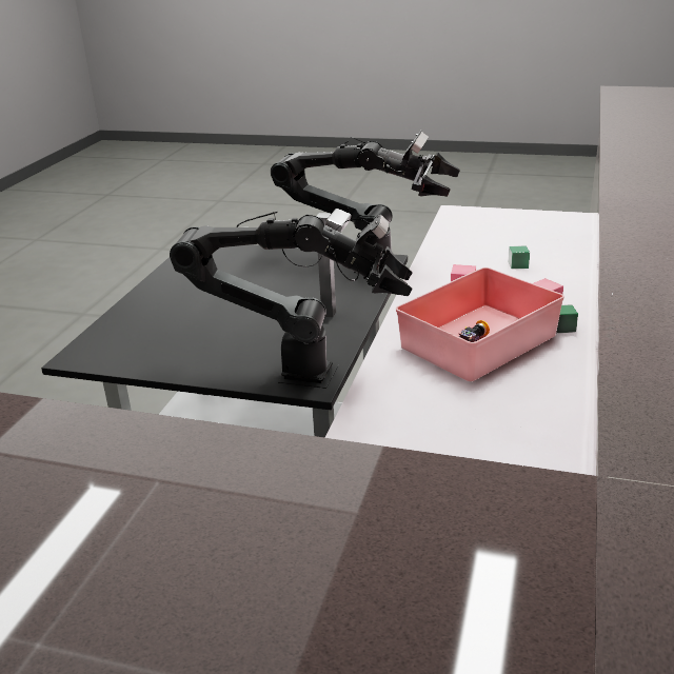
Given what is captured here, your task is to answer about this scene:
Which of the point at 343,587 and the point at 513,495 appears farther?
the point at 513,495

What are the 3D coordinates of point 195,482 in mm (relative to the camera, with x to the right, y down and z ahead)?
(-227, 233, 1287)

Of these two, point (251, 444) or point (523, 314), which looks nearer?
point (251, 444)

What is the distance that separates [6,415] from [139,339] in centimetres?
50.0

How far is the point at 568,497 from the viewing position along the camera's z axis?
1.222m

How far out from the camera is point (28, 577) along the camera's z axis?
111.9 centimetres

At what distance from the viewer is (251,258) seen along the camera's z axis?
2.351 metres

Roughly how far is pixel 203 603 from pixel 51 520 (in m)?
0.310

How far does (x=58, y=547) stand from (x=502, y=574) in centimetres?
63.5

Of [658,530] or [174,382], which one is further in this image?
[174,382]

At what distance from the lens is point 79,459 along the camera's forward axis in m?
1.353

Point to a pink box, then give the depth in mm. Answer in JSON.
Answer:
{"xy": [436, 337], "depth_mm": 1722}

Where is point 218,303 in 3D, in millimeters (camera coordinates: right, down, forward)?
(-308, -86, 2095)

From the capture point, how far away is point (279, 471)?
130.5cm

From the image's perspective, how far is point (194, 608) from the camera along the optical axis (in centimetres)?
106.0

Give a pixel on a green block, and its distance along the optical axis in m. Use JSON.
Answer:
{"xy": [567, 318], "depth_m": 1.851}

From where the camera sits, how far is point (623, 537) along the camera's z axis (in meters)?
1.143

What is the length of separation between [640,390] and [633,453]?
0.200 metres

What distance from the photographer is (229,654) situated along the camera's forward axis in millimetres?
992
